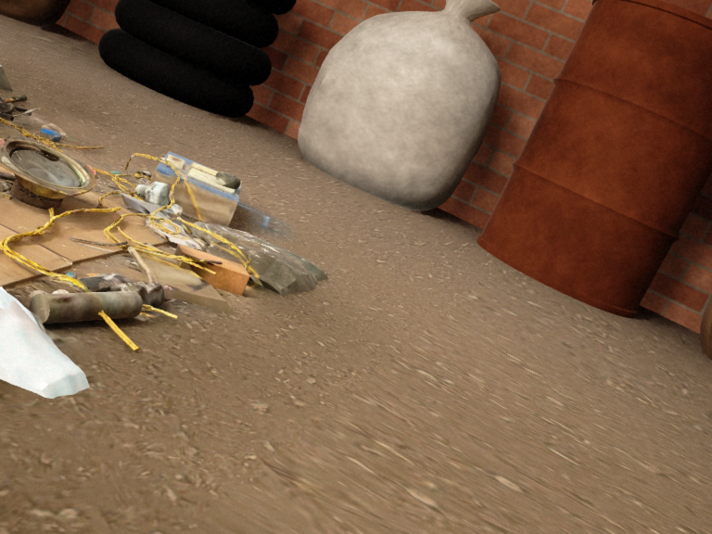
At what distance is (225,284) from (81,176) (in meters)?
0.251

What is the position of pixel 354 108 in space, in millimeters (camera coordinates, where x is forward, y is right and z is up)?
(2557, -5, 520)

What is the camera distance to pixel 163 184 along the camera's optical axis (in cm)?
127.5

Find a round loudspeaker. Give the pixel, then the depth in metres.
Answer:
[48, 174], 1.039 metres

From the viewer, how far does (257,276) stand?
1.131 metres

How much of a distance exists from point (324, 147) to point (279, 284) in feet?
5.001

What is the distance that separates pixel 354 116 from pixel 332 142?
4.51 inches

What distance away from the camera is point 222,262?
1050mm

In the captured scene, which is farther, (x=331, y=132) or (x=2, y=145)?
(x=331, y=132)

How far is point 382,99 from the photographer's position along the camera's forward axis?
2529 mm

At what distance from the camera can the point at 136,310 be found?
2.667 ft

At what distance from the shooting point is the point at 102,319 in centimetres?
78.3

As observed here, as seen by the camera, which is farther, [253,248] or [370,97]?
[370,97]

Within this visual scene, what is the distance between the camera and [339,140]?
2586 mm

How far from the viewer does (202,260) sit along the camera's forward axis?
1009mm

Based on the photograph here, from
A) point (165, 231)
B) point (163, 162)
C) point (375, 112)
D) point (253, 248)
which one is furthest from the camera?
point (375, 112)

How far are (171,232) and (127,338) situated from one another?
1.291 feet

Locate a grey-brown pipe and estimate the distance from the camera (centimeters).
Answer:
(120, 304), 79.2 centimeters

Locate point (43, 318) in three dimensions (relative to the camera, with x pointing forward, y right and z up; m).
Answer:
(0.718, -0.287, -0.047)
